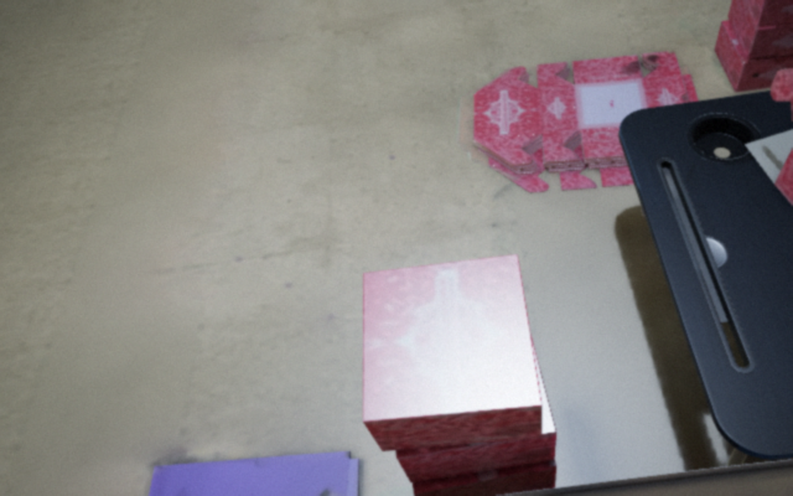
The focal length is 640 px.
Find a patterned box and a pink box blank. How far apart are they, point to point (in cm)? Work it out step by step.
Patterned box: pixel (473, 351), depth ~ 51.9 cm
Pink box blank: pixel (544, 107), depth ~ 137.4 cm
Gap in the image plane ~ 46.5 cm
Depth gap = 137.4 - 51.9 = 85.5 cm
Straight-line distance = sqrt(gap in the image plane**2 + depth gap**2) = sqrt(46.5**2 + 85.5**2) = 97.3 cm
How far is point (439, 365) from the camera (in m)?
0.52
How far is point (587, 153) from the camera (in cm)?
128.2
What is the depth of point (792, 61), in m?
1.27
